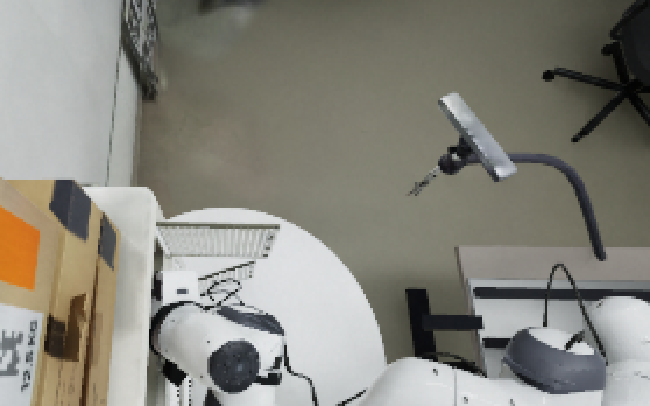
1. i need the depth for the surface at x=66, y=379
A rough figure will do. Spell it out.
Forty centimetres.
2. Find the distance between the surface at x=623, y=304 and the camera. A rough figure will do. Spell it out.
Ninety-six centimetres.
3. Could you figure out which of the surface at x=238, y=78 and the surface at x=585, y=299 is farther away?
The surface at x=238, y=78.
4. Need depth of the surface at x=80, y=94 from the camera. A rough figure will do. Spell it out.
One hundred twenty-eight centimetres.
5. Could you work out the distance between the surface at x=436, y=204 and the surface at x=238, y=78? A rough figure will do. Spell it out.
One hundred twenty-one centimetres.
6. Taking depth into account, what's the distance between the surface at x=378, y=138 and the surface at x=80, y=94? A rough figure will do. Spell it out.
One hundred fifty-nine centimetres.
